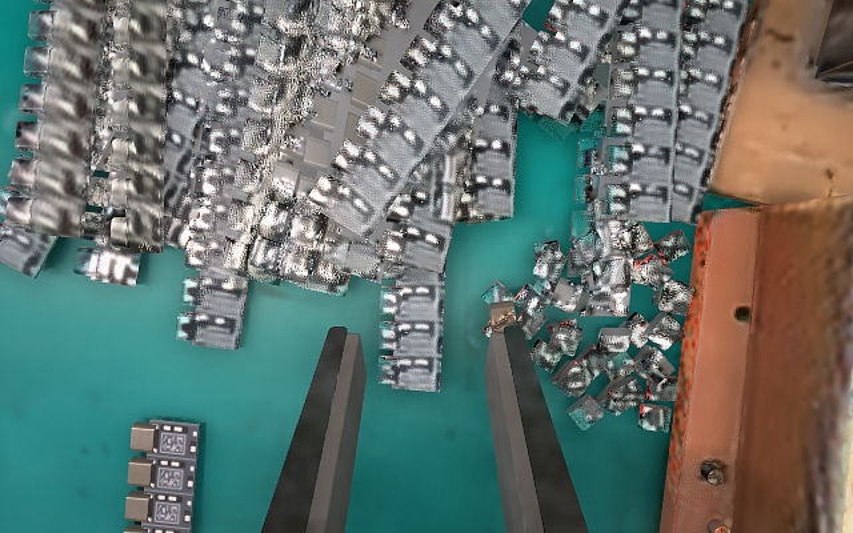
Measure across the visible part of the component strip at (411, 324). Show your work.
Physical size ≈ 1.9 cm
Edge pixels: (380, 323), (442, 326)
Apparent size = sqrt((442 - 380)^2 + (326 - 323)^2) = 62 px
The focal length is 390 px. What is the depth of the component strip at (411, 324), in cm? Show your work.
Depth = focal length * physical size / apparent size = 390 * 1.9 / 62 = 12.0 cm
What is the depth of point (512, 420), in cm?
7.4
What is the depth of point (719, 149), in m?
0.113
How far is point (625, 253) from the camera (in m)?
0.113
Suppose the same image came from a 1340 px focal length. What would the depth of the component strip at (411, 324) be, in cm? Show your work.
Depth = focal length * physical size / apparent size = 1340 * 1.9 / 62 = 41.1 cm
